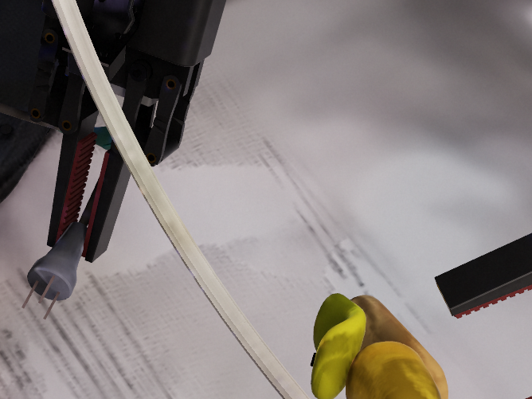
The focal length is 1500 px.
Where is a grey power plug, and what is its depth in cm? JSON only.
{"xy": [55, 266], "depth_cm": 85.8}
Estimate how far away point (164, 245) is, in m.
1.105
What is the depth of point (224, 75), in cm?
119.0
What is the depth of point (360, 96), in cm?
119.6
